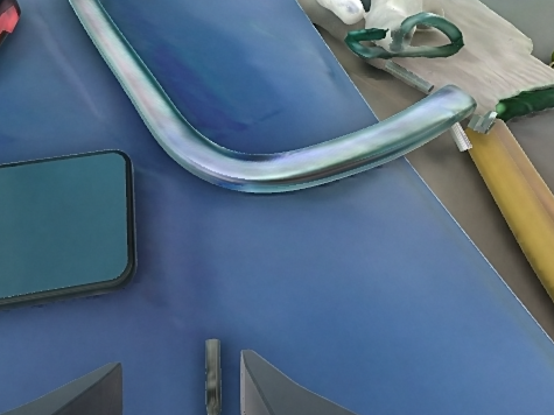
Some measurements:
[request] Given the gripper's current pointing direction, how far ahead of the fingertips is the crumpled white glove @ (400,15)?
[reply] Still 16.4 cm.
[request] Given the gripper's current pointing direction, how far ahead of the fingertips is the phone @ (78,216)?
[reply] Still 9.6 cm.
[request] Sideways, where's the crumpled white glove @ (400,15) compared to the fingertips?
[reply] Close to 12.2 cm to the right.
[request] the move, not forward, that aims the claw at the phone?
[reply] 5.8 cm to the left and 1.8 cm up.
